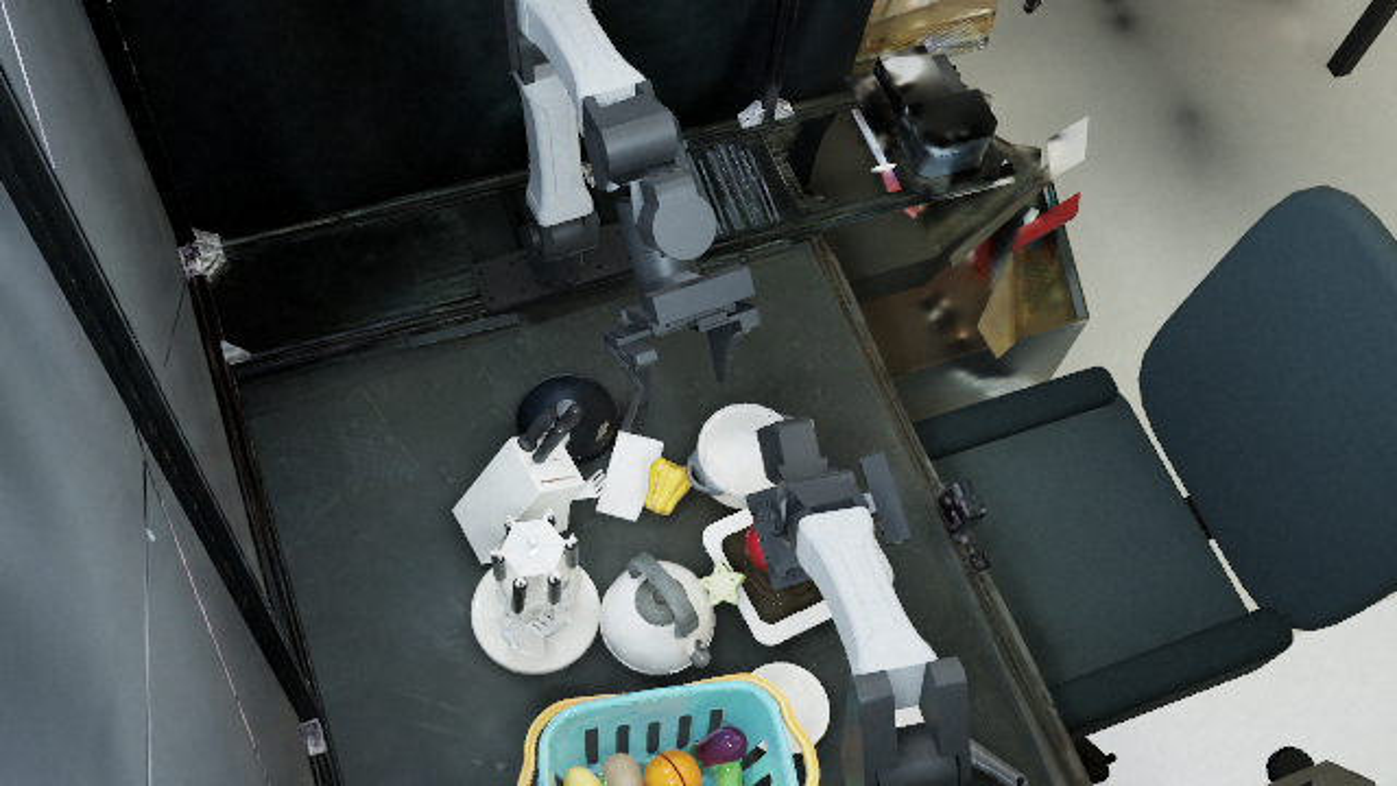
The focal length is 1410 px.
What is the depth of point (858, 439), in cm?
168.5
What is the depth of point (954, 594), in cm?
160.2
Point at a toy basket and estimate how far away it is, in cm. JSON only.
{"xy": [745, 708], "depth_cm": 141.9}
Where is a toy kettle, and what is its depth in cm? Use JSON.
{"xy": [682, 642], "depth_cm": 148.7}
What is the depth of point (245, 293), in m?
1.70
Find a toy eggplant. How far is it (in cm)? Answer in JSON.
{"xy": [719, 749], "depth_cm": 142.6}
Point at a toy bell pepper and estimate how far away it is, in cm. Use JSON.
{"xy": [671, 477], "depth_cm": 158.5}
